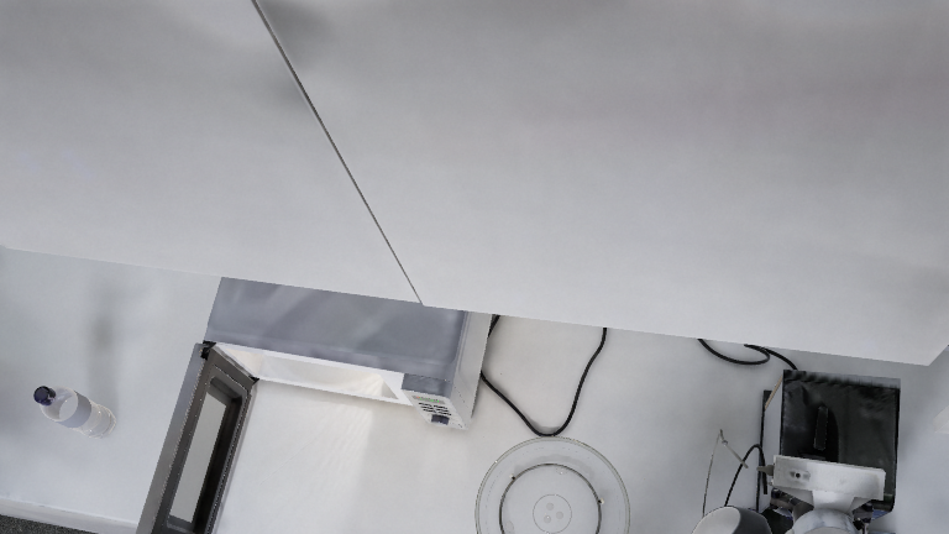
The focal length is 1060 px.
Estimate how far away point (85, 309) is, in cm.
211.1
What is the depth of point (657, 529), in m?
1.81
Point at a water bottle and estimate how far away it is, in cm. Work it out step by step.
Position in the image: (69, 404)
Endpoints: (70, 428), (86, 396)
Size in the image = √((86 - 70)² + (428 - 396)²) = 36 px
Actual size ≈ 6.3 cm
Depth = focal length × actual size / size in the image = 1060 × 6.3 / 36 = 185.5 cm
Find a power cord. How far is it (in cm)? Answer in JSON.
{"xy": [750, 346], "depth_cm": 179.7}
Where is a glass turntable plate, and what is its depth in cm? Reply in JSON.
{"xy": [592, 459], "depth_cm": 185.2}
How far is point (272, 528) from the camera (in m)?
1.90
